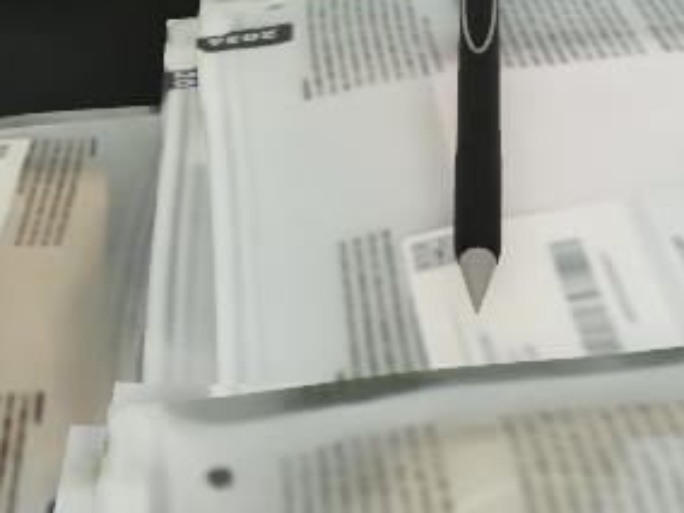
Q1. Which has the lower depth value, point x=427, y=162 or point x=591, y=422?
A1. point x=591, y=422

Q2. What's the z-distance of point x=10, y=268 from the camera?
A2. 405 millimetres

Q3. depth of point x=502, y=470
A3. 270 millimetres

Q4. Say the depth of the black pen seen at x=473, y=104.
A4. 372 millimetres

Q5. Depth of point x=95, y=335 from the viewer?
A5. 383 millimetres

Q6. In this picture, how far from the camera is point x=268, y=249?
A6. 361 millimetres

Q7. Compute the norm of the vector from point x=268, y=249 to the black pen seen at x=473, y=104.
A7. 52 millimetres

